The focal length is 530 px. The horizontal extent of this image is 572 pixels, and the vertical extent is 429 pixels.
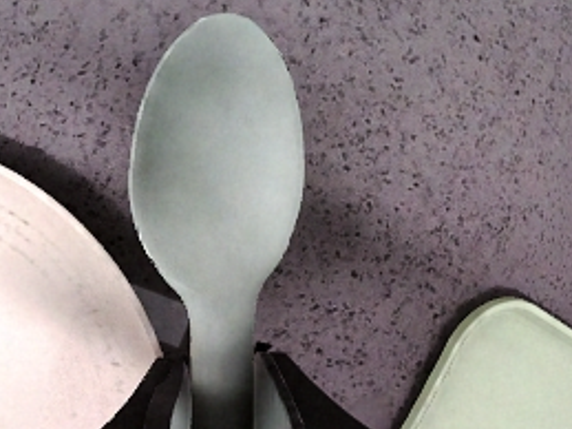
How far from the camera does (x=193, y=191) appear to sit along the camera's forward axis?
98 mm

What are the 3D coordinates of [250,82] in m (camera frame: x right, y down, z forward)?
(-0.006, -0.023, 0.092)

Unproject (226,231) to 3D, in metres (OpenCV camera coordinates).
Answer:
(-0.011, 0.003, 0.101)

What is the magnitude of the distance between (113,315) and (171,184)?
9.3 cm

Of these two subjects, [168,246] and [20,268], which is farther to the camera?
[20,268]

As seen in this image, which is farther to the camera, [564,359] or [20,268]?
[564,359]

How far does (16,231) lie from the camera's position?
0.165m

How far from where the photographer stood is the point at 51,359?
0.176 meters

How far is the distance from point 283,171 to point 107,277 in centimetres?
8.8

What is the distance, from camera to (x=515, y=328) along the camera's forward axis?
9.23 inches

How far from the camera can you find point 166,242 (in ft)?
0.314

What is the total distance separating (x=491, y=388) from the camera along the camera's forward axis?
0.234 meters

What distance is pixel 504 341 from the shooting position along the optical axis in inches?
9.18

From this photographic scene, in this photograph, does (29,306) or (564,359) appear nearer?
(29,306)

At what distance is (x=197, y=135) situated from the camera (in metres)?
0.094

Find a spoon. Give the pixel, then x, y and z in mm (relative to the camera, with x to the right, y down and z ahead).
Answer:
[232, 220], at (-10, 1, 102)

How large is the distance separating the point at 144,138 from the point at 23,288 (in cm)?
11.5

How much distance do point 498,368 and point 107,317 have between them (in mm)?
180
